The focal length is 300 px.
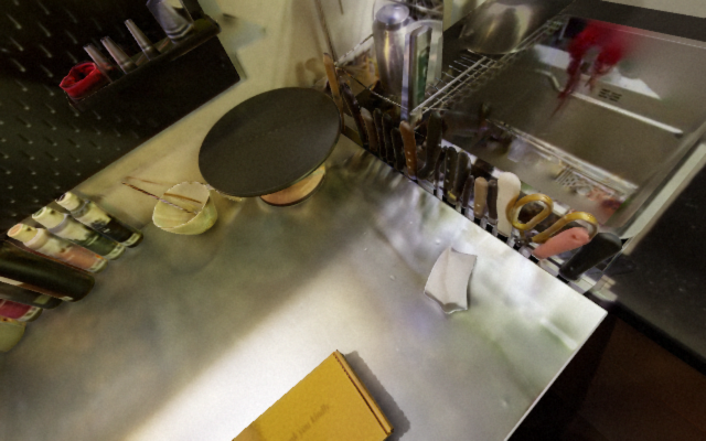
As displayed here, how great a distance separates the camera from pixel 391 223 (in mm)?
578

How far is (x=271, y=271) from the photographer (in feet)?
1.889

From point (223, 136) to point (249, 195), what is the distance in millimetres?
188

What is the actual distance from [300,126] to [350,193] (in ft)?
0.552

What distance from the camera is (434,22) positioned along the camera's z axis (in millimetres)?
693

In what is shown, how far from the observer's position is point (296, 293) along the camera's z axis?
1.774ft

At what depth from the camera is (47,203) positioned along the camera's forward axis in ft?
1.806

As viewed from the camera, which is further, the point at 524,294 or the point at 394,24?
the point at 394,24

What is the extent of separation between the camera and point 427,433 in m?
0.395

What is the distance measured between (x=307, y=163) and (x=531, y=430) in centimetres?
107.4

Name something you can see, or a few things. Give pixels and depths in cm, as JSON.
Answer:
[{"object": "black bottle", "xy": [24, 273], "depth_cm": 54.0}, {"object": "red cutter", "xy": [89, 84], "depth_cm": 42.2}, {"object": "light brown knife handle", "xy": [480, 206], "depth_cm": 51.8}, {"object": "cake turntable", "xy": [266, 151], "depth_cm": 56.6}, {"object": "yellow-handled scissors", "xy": [557, 226], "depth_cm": 41.2}, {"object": "white crumpled paper", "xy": [447, 277], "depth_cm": 48.8}]

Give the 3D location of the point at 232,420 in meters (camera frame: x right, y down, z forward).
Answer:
(-0.183, 0.303, 0.452)

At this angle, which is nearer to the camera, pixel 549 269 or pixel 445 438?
pixel 445 438

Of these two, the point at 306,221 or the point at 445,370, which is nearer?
the point at 445,370

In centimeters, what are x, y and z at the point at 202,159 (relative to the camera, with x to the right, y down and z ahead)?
(-30.0, -12.2, 59.4)

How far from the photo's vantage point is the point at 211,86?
2.014ft

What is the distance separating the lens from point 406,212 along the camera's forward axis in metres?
0.584

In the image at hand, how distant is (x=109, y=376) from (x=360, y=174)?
1.973 ft
